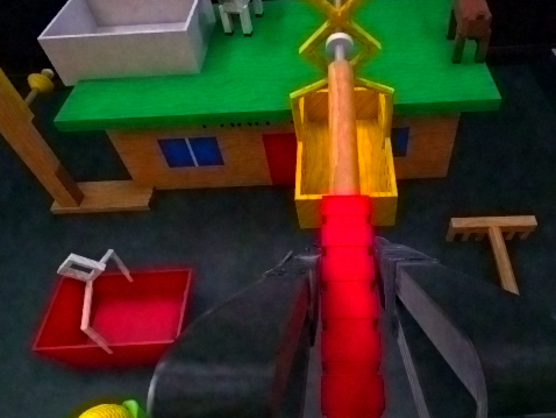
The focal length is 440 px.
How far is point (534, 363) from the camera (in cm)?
6.7
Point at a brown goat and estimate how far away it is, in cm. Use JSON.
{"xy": [477, 15], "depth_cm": 33.1}
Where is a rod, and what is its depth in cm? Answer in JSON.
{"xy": [361, 387], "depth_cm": 11.1}
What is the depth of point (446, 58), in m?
0.376
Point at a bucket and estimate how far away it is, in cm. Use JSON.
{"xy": [122, 325], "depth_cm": 38.4}
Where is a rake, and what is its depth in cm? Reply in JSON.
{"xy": [478, 227], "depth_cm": 39.9}
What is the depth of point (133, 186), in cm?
48.9
